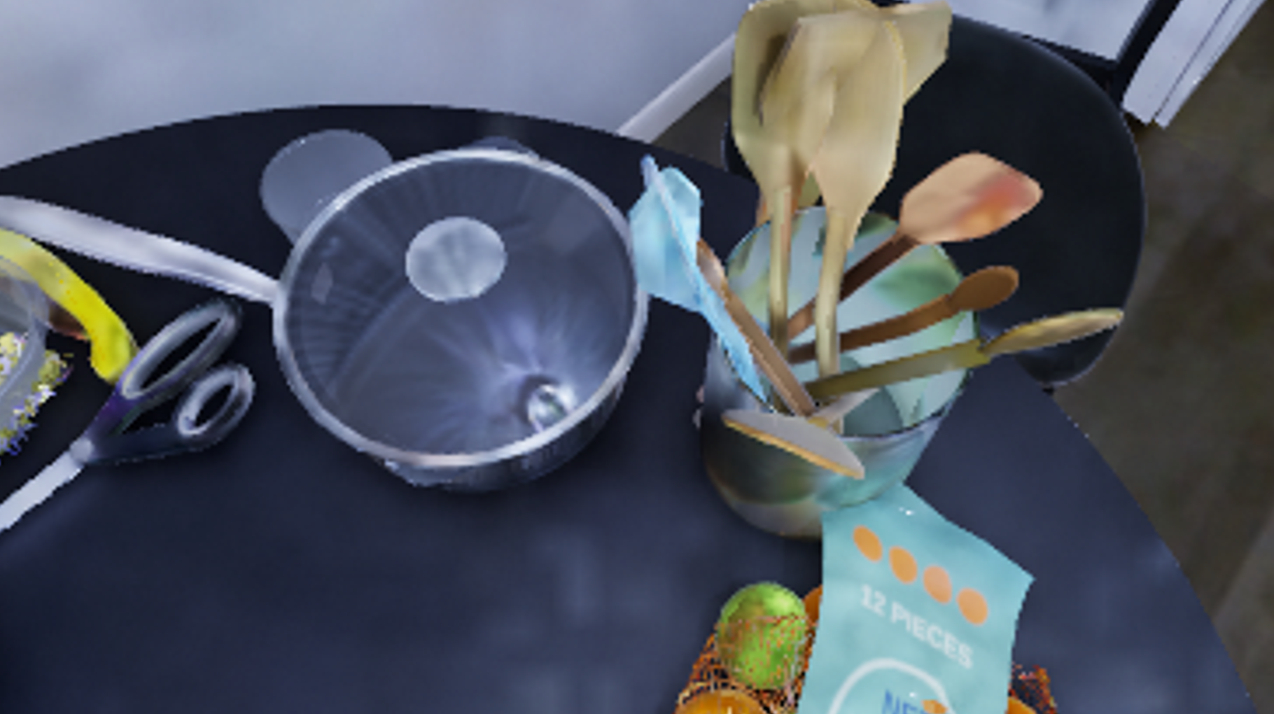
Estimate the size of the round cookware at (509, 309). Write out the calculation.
Physical span ≈ 20.0 cm
Edges: (273, 309), (646, 309)
Apparent span = 646 − 273 = 373 px
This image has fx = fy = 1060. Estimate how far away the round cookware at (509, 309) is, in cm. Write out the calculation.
Depth = focal length × physical span / apparent span = 1060 × 20.0 / 373 = 56.8 cm
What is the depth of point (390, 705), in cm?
56.2
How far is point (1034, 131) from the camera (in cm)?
116.1
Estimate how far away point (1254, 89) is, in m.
1.869
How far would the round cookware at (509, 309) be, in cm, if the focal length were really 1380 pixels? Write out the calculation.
Depth = focal length × physical span / apparent span = 1380 × 20.0 / 373 = 74.0 cm
